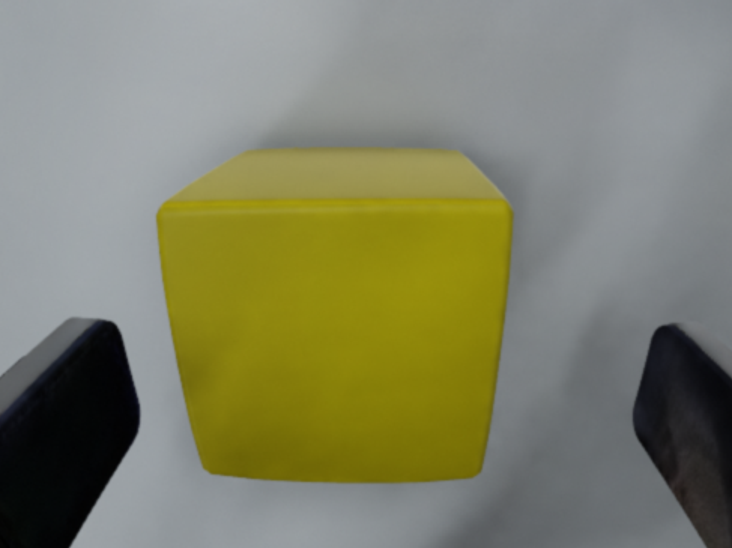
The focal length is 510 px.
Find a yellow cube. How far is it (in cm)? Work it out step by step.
Position in the image: (316, 295)
Endpoints: (168, 315), (505, 315)
Size in pixels = 505 - 168 = 337 px
Physical size ≈ 4.8 cm
Depth = focal length · physical size / size in pixels = 510 · 4.8 / 337 = 7.3 cm
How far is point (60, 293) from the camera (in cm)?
12.0
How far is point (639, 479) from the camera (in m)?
0.147
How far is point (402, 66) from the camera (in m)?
0.106
